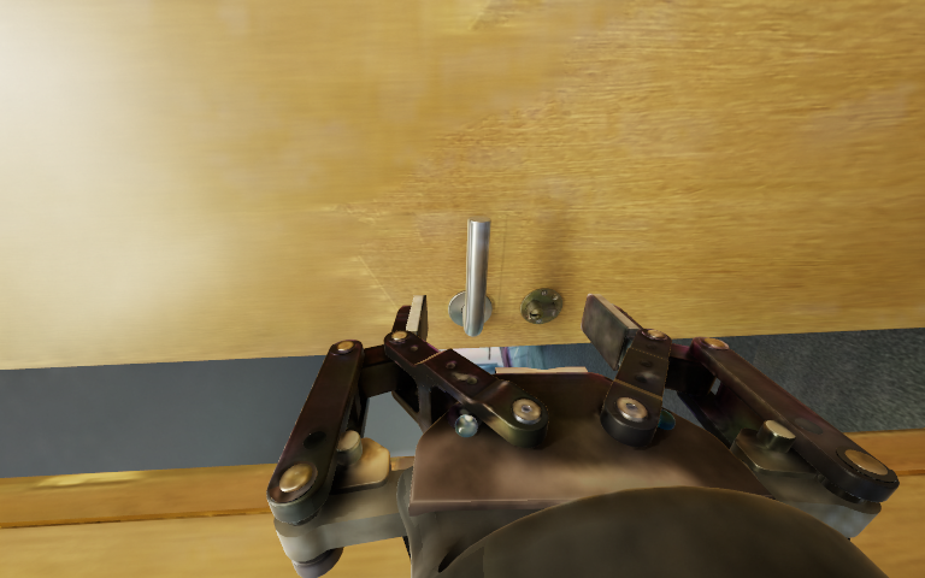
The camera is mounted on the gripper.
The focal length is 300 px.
The gripper's remaining advance to be level with pixel (0, 51) is 120 mm.
For the fingers to line up with pixel (208, 260), the hand should shift 271 mm to the left.
The side offset from the fingertips to pixel (0, 51) works out to 348 mm to the left.
The sideways correction needed to align the end effector with pixel (853, 54) is 289 mm to the right.
The axial distance from the jaws to pixel (208, 260) is 137 mm.
In image space, the end effector points at pixel (0, 51) after moving up.
